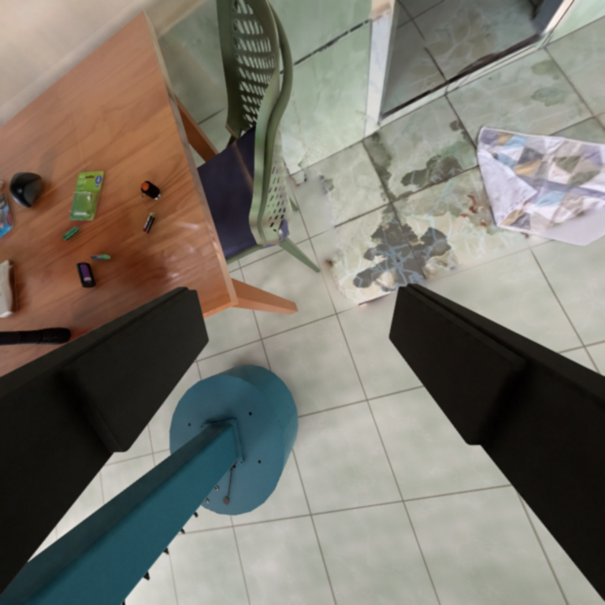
Which way is the green chair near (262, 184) from the fingertips, left or right, and how far? Give it in inches. Round it. Number only. Count left as positive.
+3

Compute the displacement from the fingertips to point (278, 59) in the end-effector frame. Give it in inches. Round it. Number only. Use signs: + is left and down and forward.
+1, -10, +14

does the tool need to go right to center on point (215, 250)
No

How much reach is still needed along the approach axis to get level with the green chair? Give it in inches. Round it. Number only.
16

